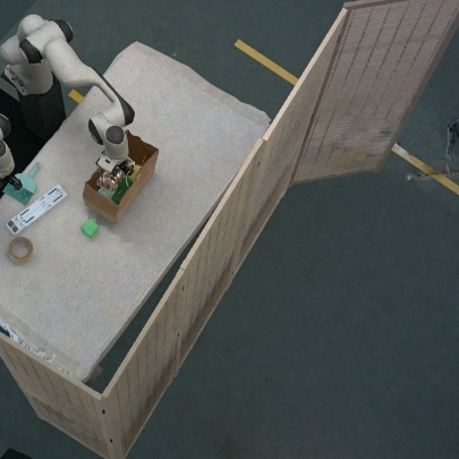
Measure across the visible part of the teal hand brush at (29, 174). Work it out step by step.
Physical size ≈ 19.1 cm
Endpoints: (14, 198), (38, 162)
Apparent size = √((38 - 14)² + (198 - 162)²) = 43 px
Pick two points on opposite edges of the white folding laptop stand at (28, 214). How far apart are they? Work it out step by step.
Physical size ≈ 28.0 cm
Endpoints: (9, 229), (63, 190)
Apparent size = √((63 - 9)² + (229 - 190)²) = 67 px
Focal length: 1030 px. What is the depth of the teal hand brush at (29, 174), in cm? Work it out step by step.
Depth = focal length × physical size / apparent size = 1030 × 19.1 / 43 = 457.5 cm
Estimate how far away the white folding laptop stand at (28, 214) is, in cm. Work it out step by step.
Depth = focal length × physical size / apparent size = 1030 × 28.0 / 67 = 430.4 cm
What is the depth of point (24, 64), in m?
4.256
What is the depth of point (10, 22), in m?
5.517
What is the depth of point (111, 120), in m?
3.829
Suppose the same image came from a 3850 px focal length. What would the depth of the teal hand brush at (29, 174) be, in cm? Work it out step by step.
Depth = focal length × physical size / apparent size = 3850 × 19.1 / 43 = 1710.1 cm
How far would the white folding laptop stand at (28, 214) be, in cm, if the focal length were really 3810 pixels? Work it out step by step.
Depth = focal length × physical size / apparent size = 3810 × 28.0 / 67 = 1592.2 cm
